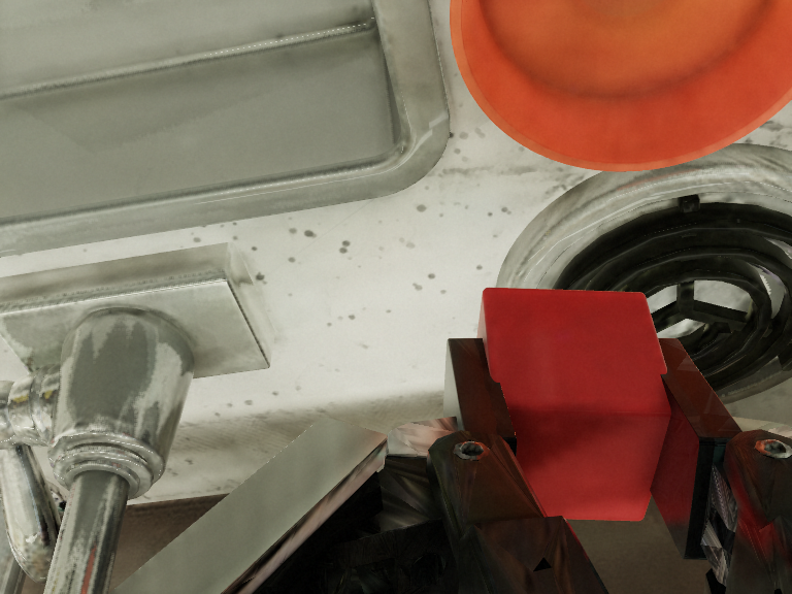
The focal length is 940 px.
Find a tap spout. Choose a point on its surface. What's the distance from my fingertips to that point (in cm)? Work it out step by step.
Where the fingertips would meet: pixel (556, 385), depth ~ 17.3 cm
Tap spout: pixel (74, 567), depth ~ 27.6 cm
Ahead = object depth - fingertip depth = 27.6 - 17.3 = 10.3 cm
Right of the fingertips ~ -12.3 cm
Down from the fingertips ~ 6.3 cm
Straight-line distance = sqrt(ahead**2 + right**2 + down**2) = sqrt(10.3**2 + (-12.3)**2 + 6.3**2) = 17.2 cm
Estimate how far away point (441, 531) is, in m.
0.122
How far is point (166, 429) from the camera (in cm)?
31.3
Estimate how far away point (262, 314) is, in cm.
35.2
